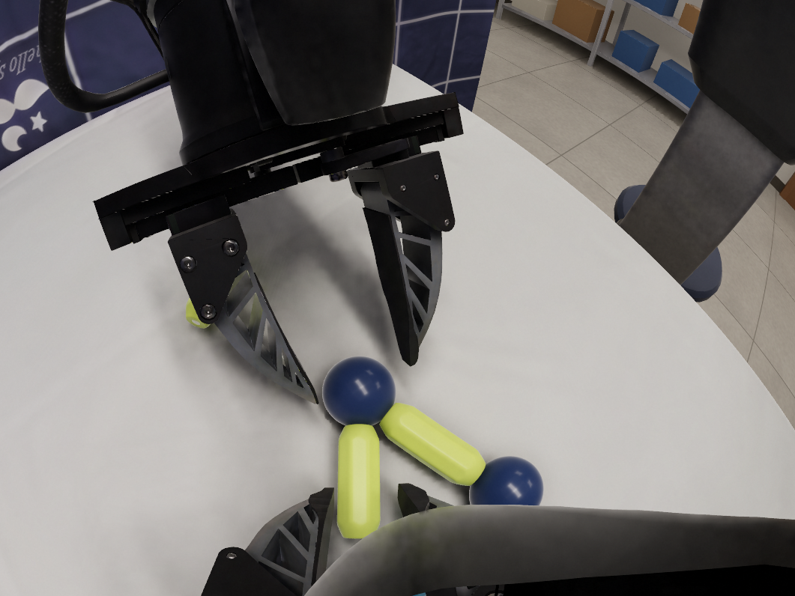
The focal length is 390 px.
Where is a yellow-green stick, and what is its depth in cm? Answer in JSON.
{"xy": [420, 437], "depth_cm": 15.3}
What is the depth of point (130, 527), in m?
0.140
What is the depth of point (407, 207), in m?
0.141
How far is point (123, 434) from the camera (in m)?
0.171
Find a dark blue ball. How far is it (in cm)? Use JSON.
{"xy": [357, 388], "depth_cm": 16.0}
